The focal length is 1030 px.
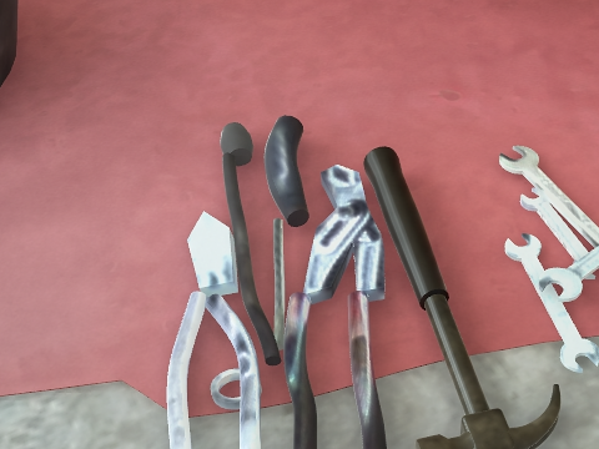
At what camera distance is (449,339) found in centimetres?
60.2

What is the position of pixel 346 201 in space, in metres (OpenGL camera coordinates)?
(0.032, 0.016, -0.703)

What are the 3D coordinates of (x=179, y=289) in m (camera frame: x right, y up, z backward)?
(-0.079, -0.043, -0.680)

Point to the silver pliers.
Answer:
[206,255]

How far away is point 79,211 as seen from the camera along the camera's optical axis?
747 mm

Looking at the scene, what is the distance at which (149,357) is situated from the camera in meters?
0.642

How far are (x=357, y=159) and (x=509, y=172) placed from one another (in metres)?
0.111

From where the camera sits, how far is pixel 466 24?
2.821 ft

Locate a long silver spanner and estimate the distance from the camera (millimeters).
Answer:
[584,225], 671 millimeters

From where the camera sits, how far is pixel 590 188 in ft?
2.307

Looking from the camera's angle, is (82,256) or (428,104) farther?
(428,104)

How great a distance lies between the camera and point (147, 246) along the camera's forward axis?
71.3 cm

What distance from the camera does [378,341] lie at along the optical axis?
24.81 inches

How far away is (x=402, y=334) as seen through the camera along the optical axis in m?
0.631

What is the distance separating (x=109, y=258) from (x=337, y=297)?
0.539 ft

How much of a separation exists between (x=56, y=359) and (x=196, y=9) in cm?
39.4

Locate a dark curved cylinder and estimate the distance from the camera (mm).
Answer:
(280, 147), 735 mm

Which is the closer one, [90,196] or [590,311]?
[590,311]

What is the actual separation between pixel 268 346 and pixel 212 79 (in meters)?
0.301

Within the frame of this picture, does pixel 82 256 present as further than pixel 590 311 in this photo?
Yes
